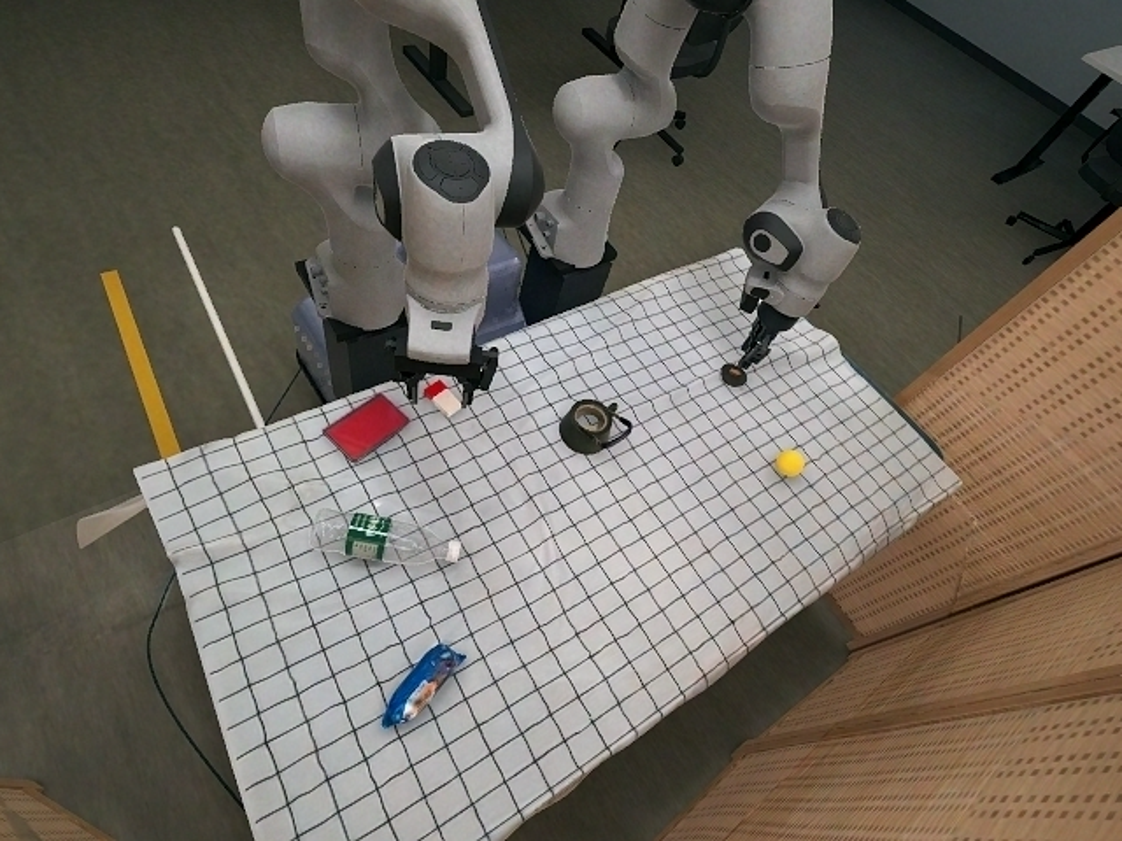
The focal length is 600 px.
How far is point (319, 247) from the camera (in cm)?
112.4
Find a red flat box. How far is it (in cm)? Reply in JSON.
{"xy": [370, 423], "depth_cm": 102.2}
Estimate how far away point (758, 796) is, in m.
1.19
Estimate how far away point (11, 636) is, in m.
1.37
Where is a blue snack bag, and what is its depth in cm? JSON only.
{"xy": [407, 694], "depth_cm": 79.0}
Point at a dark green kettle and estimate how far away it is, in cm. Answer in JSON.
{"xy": [600, 437], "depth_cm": 106.9}
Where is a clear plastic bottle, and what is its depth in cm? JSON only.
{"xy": [360, 528], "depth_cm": 86.6}
